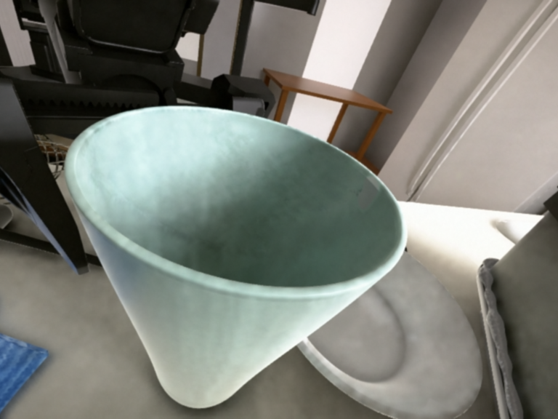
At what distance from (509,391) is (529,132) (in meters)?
1.690

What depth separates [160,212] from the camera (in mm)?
100

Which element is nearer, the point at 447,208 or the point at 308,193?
the point at 308,193

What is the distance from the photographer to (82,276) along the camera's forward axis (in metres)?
0.148

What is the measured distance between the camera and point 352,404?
0.147m

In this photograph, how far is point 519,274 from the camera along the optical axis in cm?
19.4

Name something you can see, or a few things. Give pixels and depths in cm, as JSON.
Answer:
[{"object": "light green cup", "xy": [248, 243], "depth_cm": 13.4}]

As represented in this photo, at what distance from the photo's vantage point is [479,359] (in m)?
0.153

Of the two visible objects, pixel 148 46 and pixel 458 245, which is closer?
pixel 148 46

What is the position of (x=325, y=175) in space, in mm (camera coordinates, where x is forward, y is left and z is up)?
(103, -18, 14)

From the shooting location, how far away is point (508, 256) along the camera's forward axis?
218mm

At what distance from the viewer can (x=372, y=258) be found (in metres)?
0.068

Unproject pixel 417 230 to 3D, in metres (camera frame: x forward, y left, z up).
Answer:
(0.337, -0.175, -0.028)

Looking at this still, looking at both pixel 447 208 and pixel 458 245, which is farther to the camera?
pixel 447 208

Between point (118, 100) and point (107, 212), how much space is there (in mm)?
91

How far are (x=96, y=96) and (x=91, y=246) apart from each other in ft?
0.370

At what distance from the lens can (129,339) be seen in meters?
0.130

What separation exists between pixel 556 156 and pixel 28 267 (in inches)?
71.40
